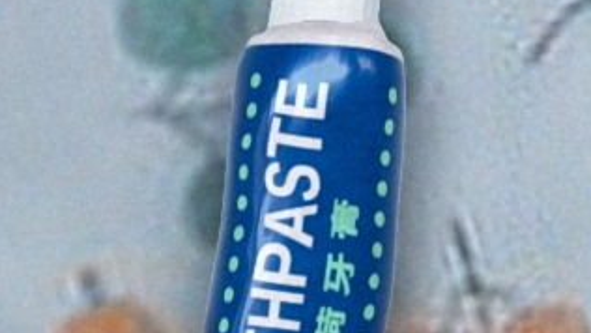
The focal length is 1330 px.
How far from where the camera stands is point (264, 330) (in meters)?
0.273

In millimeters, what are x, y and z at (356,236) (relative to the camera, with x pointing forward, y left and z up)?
(278, -13, -15)

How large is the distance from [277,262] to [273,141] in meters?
0.025

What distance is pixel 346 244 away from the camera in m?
0.277

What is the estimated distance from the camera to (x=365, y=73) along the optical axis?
280 millimetres

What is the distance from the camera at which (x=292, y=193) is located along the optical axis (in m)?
0.277

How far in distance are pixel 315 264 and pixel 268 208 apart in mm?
15

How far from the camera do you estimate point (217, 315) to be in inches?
10.98

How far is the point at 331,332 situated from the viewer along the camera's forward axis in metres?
0.274

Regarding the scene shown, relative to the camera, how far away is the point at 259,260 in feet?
0.906

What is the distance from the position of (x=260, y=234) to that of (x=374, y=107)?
3.6 centimetres

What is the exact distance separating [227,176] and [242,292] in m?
0.027

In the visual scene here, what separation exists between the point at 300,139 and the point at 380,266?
0.032 m

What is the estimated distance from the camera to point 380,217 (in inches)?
11.12

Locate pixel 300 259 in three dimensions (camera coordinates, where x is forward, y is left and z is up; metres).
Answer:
(0.276, -0.001, -0.019)

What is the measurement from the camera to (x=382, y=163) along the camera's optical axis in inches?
11.12

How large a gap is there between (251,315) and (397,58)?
0.210 feet

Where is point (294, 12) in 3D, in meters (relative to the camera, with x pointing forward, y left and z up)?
(0.287, 0.000, 0.033)
